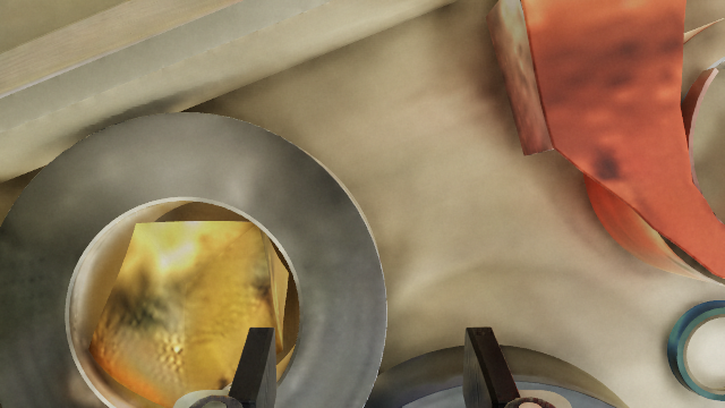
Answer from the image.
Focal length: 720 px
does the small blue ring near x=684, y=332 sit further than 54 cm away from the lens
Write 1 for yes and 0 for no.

0

